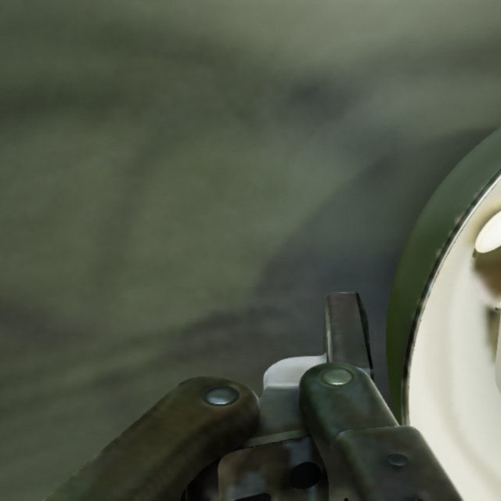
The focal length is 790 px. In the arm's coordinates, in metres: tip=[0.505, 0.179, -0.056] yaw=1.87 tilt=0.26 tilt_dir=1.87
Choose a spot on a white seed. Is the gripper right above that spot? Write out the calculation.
White seed: pixel (495, 229)
Where the gripper would land: (393, 302)
Error right in the image ≈ 0.040 m
Error up in the image ≈ 0.009 m
Image right, in the arm's axes = (cos(yaw), sin(yaw)) = (cos(1.87), sin(1.87)) = (-0.295, 0.956)
Image up, in the arm's axes = (-sin(yaw), cos(yaw)) = (-0.956, -0.295)
Move = error right × image right + error up × image up = 0.040 × (-0.295, 0.956) + 0.009 × (-0.956, -0.295) = (-0.020, 0.036) m
New position = tip + move = (0.505, 0.179) + (-0.020, 0.036) = (0.485, 0.215) m
Length of the move = √((-0.020)² + 0.036²) = 0.041 m
Lined up (within 0.02 m)? 0.041 ≥ 0.02, so no
